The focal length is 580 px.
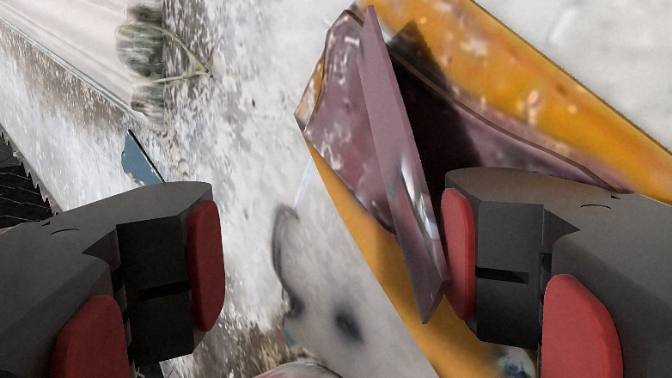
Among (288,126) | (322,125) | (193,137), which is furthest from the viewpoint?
(193,137)

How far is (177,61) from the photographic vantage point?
1.365 ft

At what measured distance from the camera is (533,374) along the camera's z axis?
0.672 ft

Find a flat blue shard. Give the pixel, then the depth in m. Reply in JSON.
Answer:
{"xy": [137, 164], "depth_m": 0.519}

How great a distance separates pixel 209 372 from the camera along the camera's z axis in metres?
0.471

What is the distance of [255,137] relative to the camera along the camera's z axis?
1.124 feet

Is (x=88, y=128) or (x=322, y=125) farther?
(x=88, y=128)

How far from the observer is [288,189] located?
0.323 meters

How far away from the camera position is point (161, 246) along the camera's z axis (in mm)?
144

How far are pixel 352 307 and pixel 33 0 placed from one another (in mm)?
528

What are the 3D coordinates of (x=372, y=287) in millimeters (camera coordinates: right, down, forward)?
(17, 47, 276)

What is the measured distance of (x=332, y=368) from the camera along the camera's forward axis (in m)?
0.317

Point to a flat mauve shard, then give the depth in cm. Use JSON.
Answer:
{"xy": [426, 236], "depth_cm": 17.6}

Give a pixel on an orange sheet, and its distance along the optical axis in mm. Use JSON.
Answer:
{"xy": [616, 147], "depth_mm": 168}

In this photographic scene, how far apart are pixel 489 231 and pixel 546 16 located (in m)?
0.078

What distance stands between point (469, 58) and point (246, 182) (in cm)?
19.2

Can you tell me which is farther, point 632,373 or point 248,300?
point 248,300

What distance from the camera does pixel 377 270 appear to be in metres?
0.266

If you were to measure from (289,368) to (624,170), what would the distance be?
0.218 metres

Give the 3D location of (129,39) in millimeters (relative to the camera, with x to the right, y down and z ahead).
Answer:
(-149, -107, 420)
